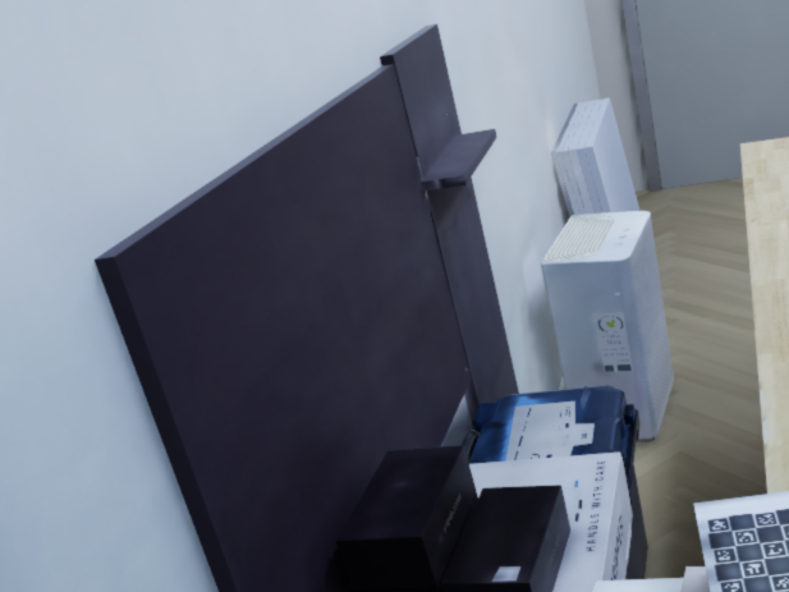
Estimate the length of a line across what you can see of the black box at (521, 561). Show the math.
True size ≈ 13.0 cm
Endpoints: (457, 543), (557, 572)
Size in pixels = √((557 - 457)² + (572 - 543)²) = 104 px
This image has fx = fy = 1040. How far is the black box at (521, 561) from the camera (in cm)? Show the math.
Distance from the camera = focal length × true size / size in pixels = 1040 × 13.0 / 104 = 130.0 cm
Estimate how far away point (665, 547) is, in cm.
221.1
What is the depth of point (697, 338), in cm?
306.8
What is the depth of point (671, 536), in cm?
224.2
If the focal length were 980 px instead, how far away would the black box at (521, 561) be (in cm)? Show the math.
Distance from the camera = focal length × true size / size in pixels = 980 × 13.0 / 104 = 122.5 cm
